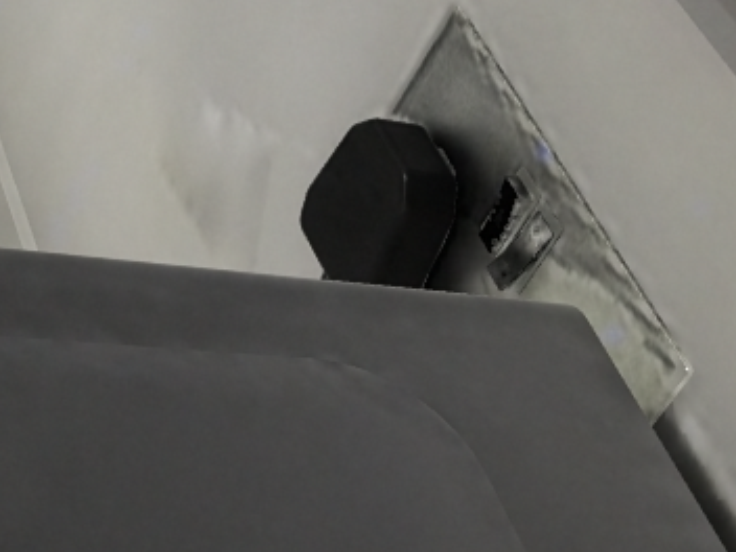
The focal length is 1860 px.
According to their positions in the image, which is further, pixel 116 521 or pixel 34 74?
pixel 34 74

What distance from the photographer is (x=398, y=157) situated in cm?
52.4

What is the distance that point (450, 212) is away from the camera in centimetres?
52.7

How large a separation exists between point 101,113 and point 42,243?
0.067m

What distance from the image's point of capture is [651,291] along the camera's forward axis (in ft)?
1.526

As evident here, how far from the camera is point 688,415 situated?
0.451 metres

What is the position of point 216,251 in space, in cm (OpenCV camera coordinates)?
(-5.3, -0.8, 64.7)

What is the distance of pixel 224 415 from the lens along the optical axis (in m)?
0.345

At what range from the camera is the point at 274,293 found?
1.251 feet

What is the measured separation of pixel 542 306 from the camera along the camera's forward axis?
1.398 ft

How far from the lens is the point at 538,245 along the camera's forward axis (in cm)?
49.8

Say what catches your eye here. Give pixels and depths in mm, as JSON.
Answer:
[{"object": "socket switch", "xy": [492, 237], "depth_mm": 515}, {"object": "black plug", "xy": [392, 233], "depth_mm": 522}]

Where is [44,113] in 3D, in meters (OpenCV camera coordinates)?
(-0.136, -0.068, 0.778)

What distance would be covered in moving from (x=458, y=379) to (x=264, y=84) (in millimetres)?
263

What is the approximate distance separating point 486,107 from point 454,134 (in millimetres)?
16

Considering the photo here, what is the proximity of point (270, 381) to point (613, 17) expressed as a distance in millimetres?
175
